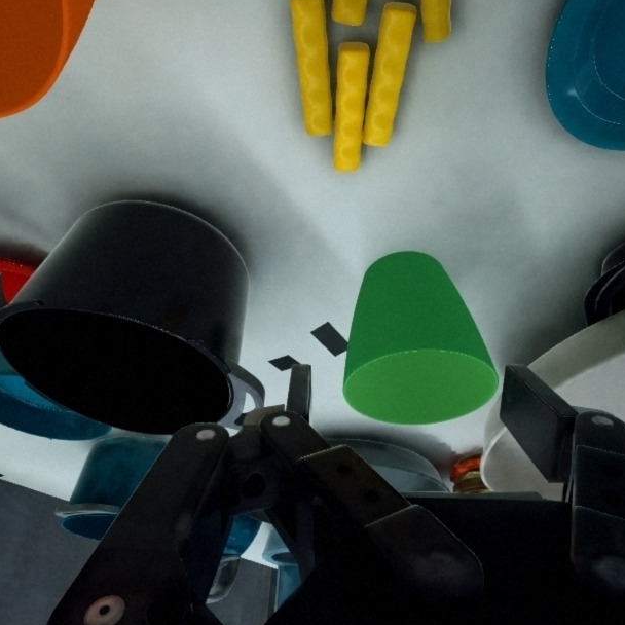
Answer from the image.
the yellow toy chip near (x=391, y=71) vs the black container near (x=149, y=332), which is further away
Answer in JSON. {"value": "black container"}
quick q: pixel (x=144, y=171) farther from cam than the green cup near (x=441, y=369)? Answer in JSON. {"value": false}
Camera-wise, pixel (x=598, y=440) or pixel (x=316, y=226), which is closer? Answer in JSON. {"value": "pixel (x=598, y=440)"}
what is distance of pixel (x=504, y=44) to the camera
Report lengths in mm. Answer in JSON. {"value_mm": 179}
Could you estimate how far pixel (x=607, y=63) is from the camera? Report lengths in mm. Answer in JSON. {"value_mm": 181}
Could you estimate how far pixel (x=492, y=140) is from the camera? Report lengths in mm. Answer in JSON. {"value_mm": 211}
